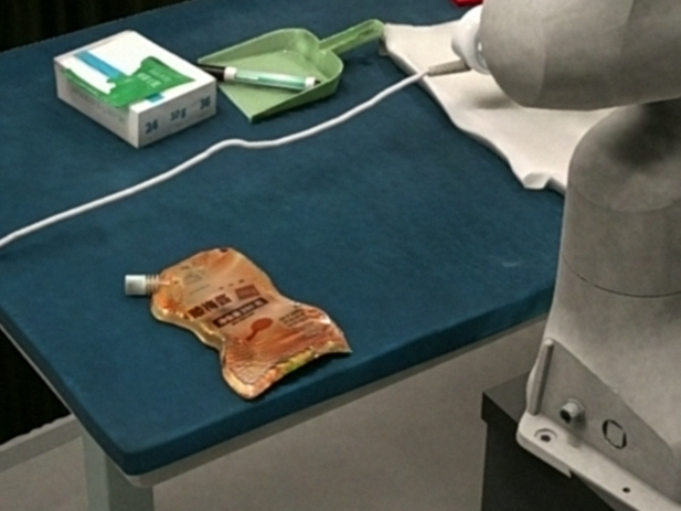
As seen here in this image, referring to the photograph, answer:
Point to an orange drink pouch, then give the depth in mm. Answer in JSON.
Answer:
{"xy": [253, 339], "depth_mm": 1465}

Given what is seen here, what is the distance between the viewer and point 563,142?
1718mm

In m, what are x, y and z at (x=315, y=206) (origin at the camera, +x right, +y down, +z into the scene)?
(-0.023, -0.044, 1.645)

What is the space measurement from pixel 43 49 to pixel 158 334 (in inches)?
19.10

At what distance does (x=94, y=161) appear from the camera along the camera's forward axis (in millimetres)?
1702

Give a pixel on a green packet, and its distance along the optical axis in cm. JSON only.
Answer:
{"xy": [148, 77], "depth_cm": 174.5}

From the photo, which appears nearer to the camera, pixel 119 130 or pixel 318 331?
pixel 318 331

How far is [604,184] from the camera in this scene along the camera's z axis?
1.242 meters

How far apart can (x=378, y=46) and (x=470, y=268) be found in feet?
1.312

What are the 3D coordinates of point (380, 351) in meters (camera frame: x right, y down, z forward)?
(0.032, 0.078, 1.477)

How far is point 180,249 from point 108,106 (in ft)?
0.699

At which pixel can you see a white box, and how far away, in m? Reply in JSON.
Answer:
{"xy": [99, 66], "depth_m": 1.765}

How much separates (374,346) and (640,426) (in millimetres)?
274

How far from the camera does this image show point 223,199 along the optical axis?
1654mm

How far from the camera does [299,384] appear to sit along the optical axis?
1442mm

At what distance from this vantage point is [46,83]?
1.819 meters

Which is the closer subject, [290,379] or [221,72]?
[290,379]

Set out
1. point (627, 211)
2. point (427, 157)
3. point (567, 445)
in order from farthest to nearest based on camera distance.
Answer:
point (427, 157)
point (567, 445)
point (627, 211)

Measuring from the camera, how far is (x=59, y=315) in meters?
1.510

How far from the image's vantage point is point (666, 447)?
1271 mm

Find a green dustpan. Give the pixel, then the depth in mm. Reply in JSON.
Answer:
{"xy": [302, 50], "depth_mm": 1861}
